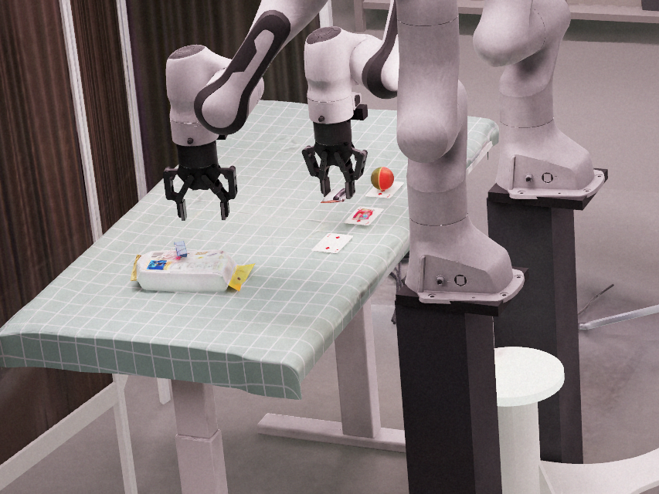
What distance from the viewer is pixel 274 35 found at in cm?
394.8

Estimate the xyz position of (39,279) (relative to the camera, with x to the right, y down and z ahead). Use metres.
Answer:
(-0.605, 0.068, 4.606)

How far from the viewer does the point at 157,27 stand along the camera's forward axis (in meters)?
5.11

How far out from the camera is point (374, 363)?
5.14 m

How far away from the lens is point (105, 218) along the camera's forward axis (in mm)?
4865

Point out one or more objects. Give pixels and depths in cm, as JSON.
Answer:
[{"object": "playing card", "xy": [330, 243], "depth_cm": 440.8}, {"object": "light stand", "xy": [635, 312], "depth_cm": 549.3}]

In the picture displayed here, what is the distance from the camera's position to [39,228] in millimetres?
4584

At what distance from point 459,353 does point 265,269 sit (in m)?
0.44

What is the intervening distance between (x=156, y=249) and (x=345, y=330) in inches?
29.94

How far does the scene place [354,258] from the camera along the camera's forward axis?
434.3cm

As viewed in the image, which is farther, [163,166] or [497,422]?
[163,166]

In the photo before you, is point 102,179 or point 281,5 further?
point 102,179

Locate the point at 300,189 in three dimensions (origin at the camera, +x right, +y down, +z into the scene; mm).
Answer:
(-62, -122, 4689)

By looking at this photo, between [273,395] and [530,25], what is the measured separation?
94.7 centimetres

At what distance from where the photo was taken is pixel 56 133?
4583 mm

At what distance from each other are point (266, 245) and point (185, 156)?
0.36 m

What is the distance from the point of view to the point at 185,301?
4.23 meters

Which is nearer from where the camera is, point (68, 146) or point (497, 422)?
point (497, 422)
